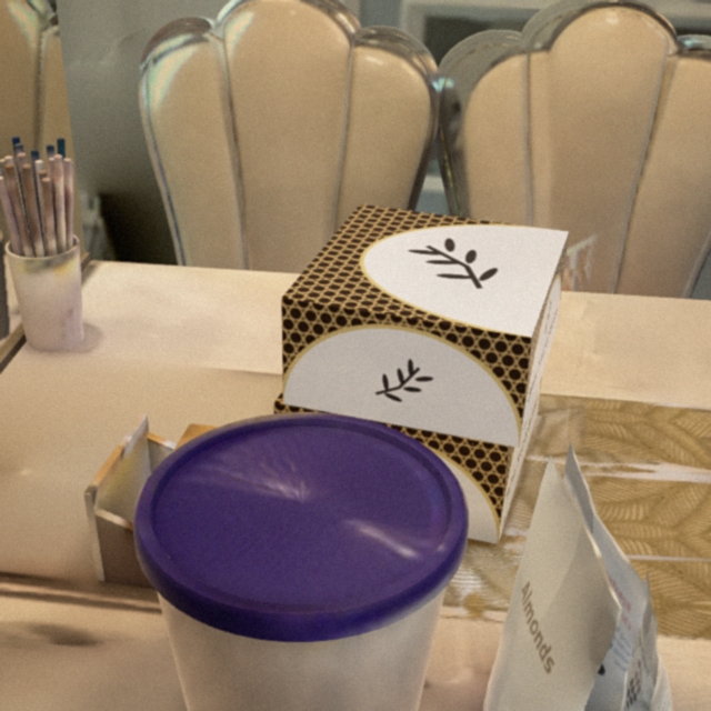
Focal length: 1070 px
Prompt: i need the depth for the cylindrical holder at (x=46, y=330)
Answer in m.
Response: Around 1.201 metres

Prompt: i need the depth for the purple lid at (x=367, y=513)
Answer in m.
Response: Around 0.673 metres

Prompt: i need the depth for the white pouch at (x=537, y=656)
Answer in m.
Response: Around 0.656 metres

Prompt: i need the depth for the point at (x=451, y=272)
Answer in m.
Response: Around 0.924 metres

Prompt: i need the depth for the point at (x=543, y=627)
Answer in m.
Response: Around 0.656 metres

Prompt: i need the depth for the point at (x=341, y=287)
Answer in m.
Response: Around 0.896 metres

Prompt: Give an estimate of the distance between the purple lid at (x=367, y=513) and the cylindrical holder at (x=46, y=330). Answer in m.
Response: Around 0.649 metres

Prompt: Estimate the distance from the camera to the point at (x=161, y=69). Answer in m.
Response: Around 1.581 metres

